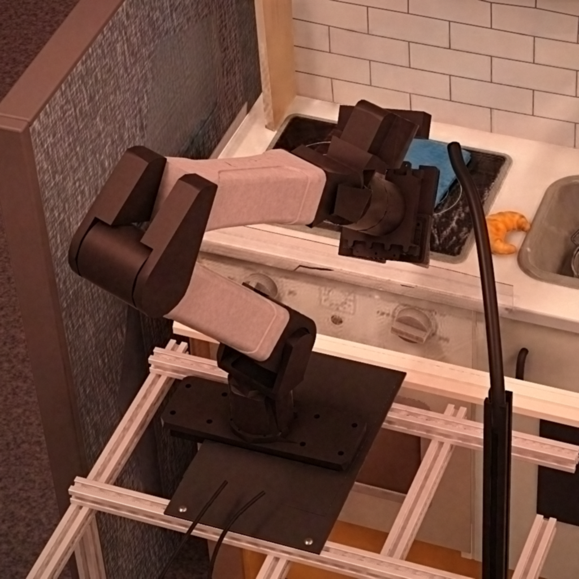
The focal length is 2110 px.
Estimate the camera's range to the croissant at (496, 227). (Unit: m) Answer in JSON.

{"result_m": 2.31}

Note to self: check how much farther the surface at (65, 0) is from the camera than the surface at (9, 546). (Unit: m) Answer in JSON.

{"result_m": 0.96}

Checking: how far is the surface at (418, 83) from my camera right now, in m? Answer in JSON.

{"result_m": 2.46}

